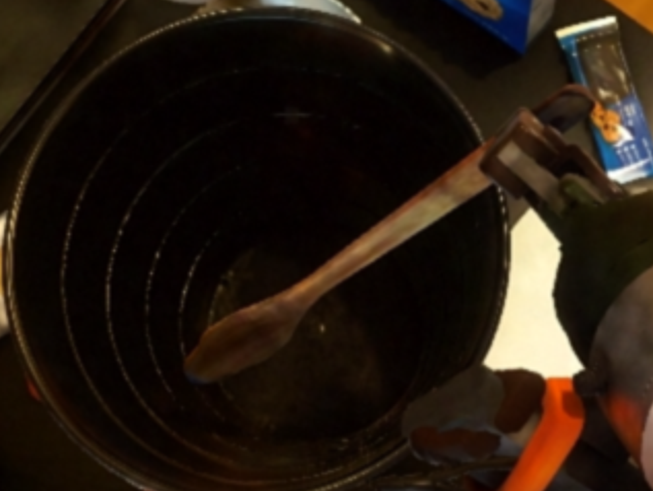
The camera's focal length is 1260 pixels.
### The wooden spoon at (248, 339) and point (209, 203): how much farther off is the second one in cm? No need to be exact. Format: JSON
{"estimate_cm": 16}

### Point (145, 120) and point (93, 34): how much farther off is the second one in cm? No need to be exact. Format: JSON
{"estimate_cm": 24}

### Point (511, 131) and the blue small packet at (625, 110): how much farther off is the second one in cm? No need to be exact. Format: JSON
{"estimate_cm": 44}

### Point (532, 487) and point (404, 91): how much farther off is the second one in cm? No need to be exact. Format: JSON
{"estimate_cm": 28}

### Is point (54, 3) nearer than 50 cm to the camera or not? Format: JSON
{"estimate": false}

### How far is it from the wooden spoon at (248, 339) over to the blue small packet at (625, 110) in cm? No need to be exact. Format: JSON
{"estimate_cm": 38}

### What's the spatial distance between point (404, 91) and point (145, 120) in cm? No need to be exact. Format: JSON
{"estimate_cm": 16}

